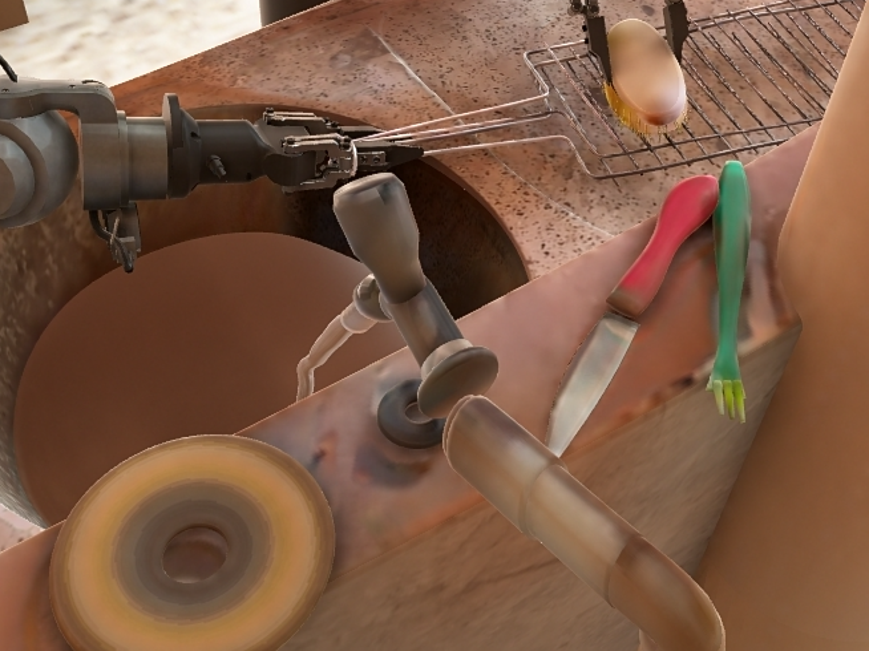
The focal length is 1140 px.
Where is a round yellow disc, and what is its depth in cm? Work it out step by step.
Position in the image: (287, 581)
Opposite edges: (55, 542), (334, 542)
Apparent size = 334 - 55 = 279 px
True size: about 9.3 cm
Depth = focal length * true size / apparent size = 1140 * 9.3 / 279 = 38.0 cm
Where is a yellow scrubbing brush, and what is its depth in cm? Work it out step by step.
Position in the image: (646, 96)
Opposite edges: (605, 91), (680, 68)
Apparent size = sqrt((680 - 605)^2 + (91 - 68)^2) = 78 px
True size: about 6.0 cm
Depth = focal length * true size / apparent size = 1140 * 6.0 / 78 = 87.7 cm
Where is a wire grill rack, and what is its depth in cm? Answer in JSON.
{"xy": [811, 20], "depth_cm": 104.4}
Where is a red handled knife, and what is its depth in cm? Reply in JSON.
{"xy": [642, 283], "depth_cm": 44.6}
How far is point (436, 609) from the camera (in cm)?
43.3
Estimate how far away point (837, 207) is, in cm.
40.3
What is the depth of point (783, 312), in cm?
44.3
